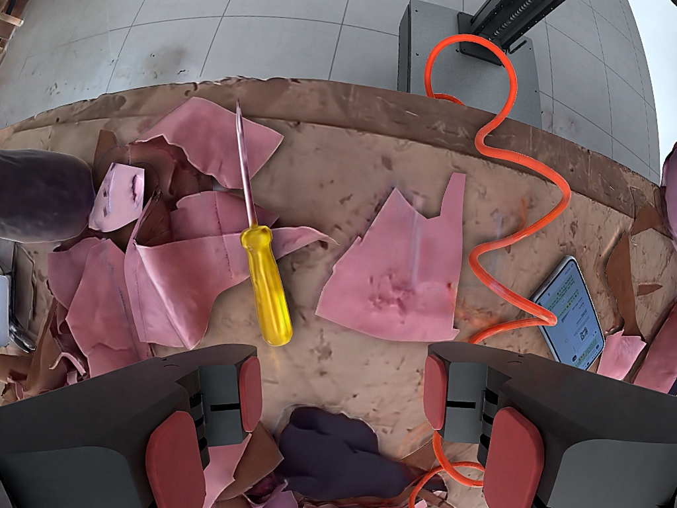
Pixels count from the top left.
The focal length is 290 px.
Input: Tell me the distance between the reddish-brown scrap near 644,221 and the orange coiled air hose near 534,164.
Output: 30.9 cm
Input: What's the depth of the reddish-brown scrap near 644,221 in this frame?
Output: 25.0 cm
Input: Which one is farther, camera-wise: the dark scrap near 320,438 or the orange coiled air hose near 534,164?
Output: the dark scrap
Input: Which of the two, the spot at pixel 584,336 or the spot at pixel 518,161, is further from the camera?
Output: the spot at pixel 584,336
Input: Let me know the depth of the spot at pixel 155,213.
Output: 18.6 cm
